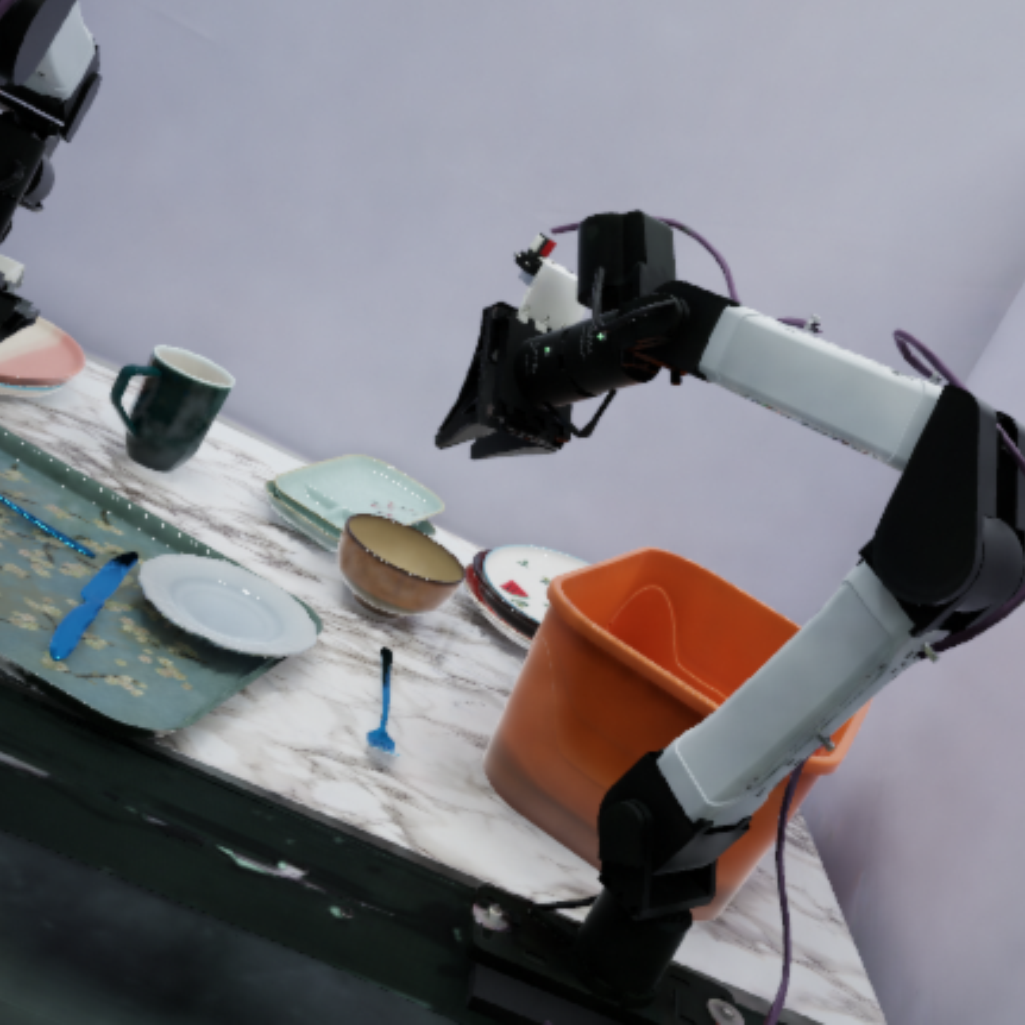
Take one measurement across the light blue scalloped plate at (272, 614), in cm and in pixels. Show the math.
Real span ≈ 15.1 cm
Edge pixels: (142, 564), (311, 648)
Apparent span = √((311 − 142)² + (648 − 564)²) = 189 px
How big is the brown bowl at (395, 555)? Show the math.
Real span ≈ 12.0 cm
Edge pixels: (337, 542), (449, 597)
Apparent span = √((449 − 337)² + (597 − 542)²) = 125 px
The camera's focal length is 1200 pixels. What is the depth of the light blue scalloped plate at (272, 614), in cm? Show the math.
Depth = focal length × real span / apparent span = 1200 × 15.1 / 189 = 95.9 cm
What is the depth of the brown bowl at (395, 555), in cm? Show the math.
Depth = focal length × real span / apparent span = 1200 × 12.0 / 125 = 115.2 cm
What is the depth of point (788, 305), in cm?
151.0
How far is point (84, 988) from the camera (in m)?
0.59
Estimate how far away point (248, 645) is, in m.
0.94
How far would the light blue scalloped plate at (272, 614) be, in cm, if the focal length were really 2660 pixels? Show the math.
Depth = focal length × real span / apparent span = 2660 × 15.1 / 189 = 212.5 cm
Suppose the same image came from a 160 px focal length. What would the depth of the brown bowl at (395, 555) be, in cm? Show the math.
Depth = focal length × real span / apparent span = 160 × 12.0 / 125 = 15.4 cm
